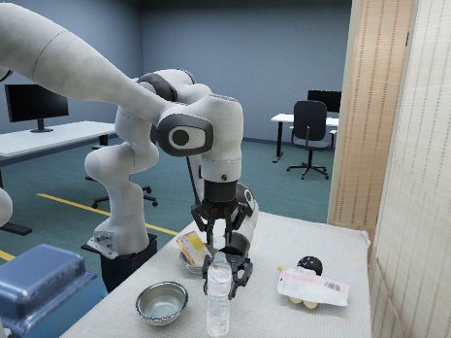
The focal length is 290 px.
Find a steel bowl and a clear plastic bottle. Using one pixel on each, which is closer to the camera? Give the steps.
Steel bowl: pixel (167, 305), depth ≈ 80.0 cm
Clear plastic bottle: pixel (216, 321), depth ≈ 69.4 cm
Depths: 69.4 < 80.0
Closer: clear plastic bottle
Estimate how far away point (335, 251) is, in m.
1.097
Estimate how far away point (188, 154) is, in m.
0.570
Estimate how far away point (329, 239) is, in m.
1.176
